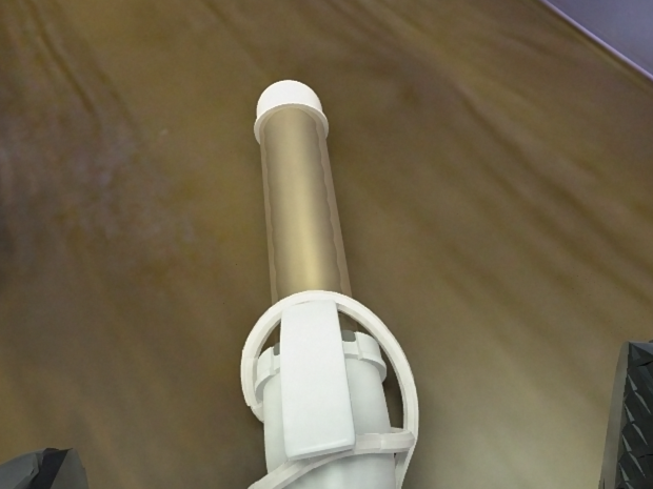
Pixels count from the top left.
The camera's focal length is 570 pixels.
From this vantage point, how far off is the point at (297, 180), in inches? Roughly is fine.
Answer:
8 in
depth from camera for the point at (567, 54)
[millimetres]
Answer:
259 mm
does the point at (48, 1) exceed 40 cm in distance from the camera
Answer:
no
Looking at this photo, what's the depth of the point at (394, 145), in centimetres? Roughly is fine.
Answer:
24 cm
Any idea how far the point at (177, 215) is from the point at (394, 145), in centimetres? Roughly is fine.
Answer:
9 cm
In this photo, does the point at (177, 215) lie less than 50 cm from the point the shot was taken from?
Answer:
yes
